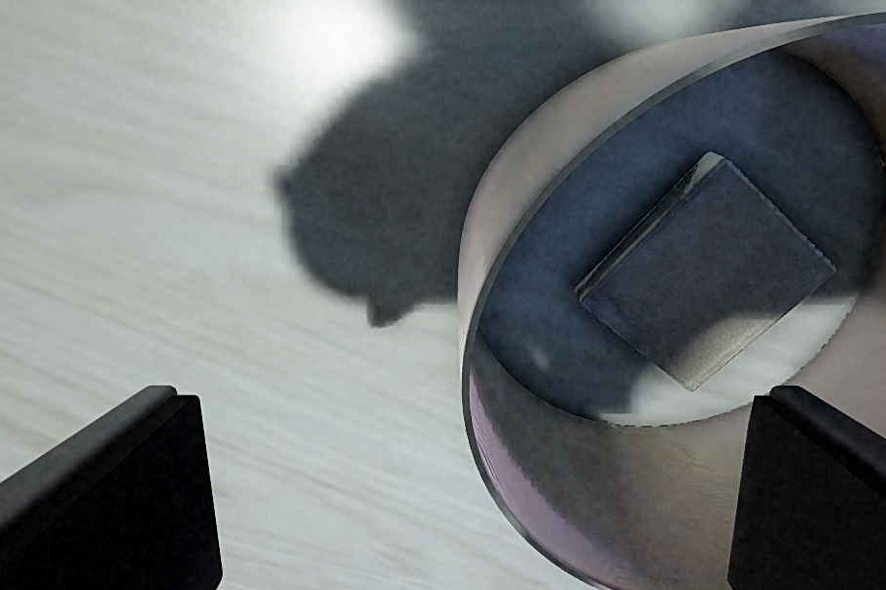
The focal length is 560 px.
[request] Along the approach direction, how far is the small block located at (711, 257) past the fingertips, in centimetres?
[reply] 7.2 centimetres
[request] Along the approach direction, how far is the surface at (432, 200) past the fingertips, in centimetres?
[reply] 8.0 centimetres
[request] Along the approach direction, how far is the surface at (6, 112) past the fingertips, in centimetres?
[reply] 7.6 centimetres
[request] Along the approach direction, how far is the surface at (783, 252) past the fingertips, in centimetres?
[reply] 7.2 centimetres
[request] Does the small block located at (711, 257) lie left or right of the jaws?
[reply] Right
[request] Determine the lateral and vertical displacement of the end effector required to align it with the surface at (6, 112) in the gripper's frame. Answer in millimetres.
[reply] Left 111 millimetres and up 54 millimetres
